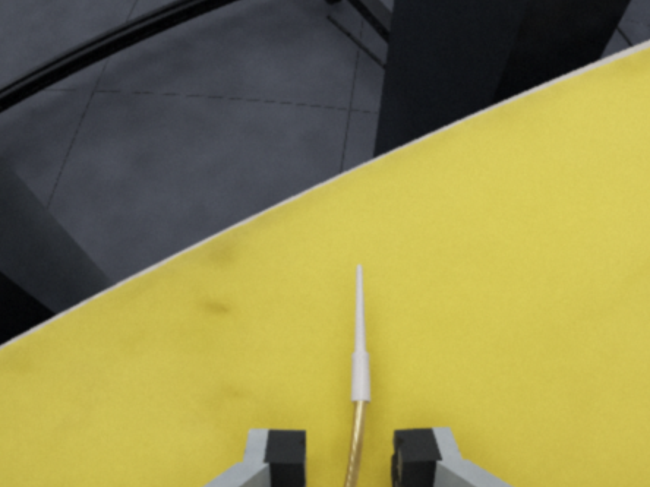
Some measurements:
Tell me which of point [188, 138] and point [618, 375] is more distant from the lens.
Point [188, 138]
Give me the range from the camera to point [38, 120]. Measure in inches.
About 47.1 inches
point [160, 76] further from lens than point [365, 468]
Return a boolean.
True
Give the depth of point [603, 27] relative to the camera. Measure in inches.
About 16.3 inches
